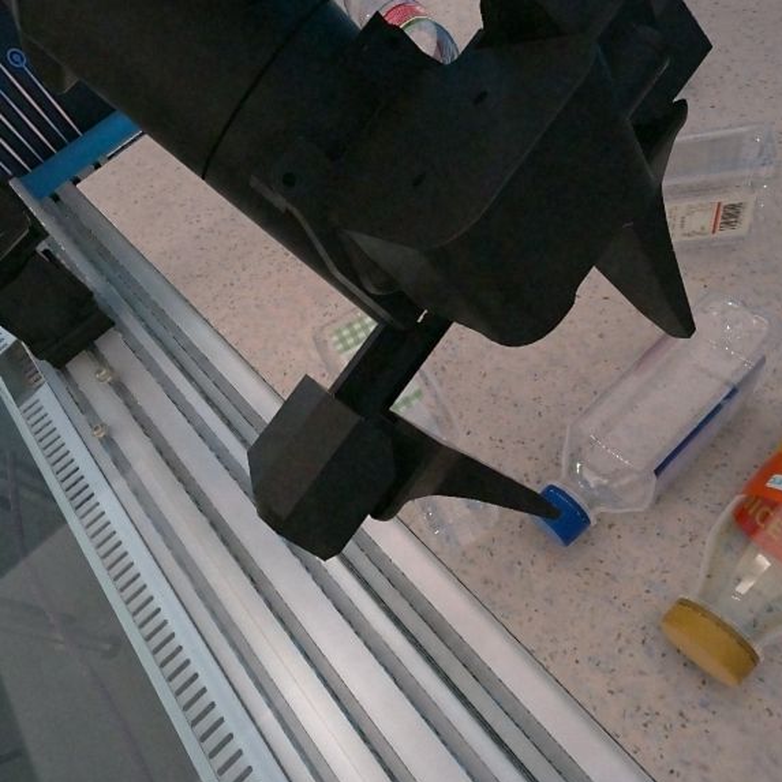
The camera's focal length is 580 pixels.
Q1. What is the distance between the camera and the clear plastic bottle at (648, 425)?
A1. ~28.3 centimeters

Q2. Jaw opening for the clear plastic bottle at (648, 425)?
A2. ~6.1 centimeters

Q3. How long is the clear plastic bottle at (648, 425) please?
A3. ~14.3 centimeters

